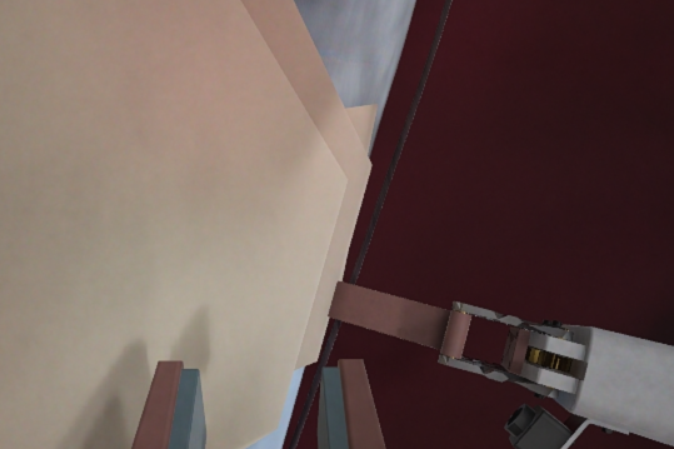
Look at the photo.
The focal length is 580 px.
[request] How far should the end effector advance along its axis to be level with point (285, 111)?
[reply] 0.088 metres.
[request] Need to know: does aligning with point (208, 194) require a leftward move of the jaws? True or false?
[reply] True.
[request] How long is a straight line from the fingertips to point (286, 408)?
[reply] 0.246 metres.
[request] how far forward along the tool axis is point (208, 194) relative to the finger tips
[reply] 0.044 metres.
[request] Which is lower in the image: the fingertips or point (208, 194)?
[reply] The fingertips.
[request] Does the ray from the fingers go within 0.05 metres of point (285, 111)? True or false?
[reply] True.
